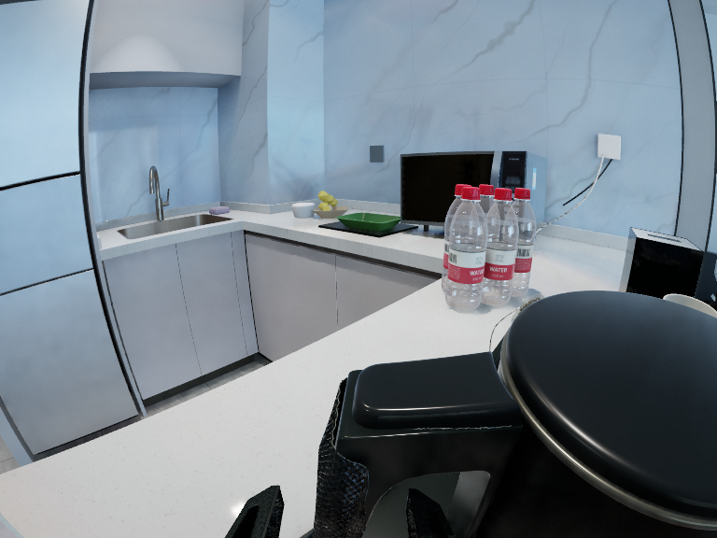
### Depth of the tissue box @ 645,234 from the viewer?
44.7 centimetres

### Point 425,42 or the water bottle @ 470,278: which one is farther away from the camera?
point 425,42

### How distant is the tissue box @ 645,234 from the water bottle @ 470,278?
34.0 centimetres

